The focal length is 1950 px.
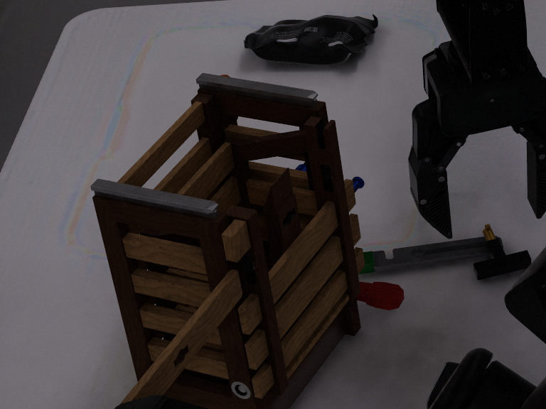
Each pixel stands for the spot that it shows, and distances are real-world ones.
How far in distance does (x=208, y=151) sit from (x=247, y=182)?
0.038m

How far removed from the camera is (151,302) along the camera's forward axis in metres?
1.441

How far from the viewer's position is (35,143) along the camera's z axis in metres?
1.852

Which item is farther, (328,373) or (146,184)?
(146,184)

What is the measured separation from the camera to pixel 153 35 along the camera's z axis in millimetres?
1990

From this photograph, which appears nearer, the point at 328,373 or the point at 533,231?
the point at 328,373

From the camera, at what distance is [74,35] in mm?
2016

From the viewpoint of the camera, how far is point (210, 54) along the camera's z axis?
6.372ft

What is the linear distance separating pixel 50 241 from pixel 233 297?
41.4cm

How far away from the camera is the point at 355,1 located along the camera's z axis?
1986 millimetres

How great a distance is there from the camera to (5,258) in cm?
170.3

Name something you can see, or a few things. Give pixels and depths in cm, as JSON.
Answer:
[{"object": "black pouch", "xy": [312, 47], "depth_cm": 188.0}, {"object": "wedge", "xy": [369, 294], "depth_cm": 152.3}, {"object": "long flat bar", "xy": [432, 257], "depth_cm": 159.9}, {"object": "long slat", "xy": [151, 385], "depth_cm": 125.7}, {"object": "slatted wooden container", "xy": [293, 304], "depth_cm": 141.5}]

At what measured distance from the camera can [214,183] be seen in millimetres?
1456

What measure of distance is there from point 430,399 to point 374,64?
72.3 cm

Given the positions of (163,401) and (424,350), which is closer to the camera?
(163,401)

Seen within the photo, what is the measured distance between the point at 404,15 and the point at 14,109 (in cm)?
157.8

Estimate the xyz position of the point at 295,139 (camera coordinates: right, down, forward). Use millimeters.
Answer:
(16, -48, 1431)

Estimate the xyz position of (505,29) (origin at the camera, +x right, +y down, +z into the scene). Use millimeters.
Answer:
(163, -123, 1368)
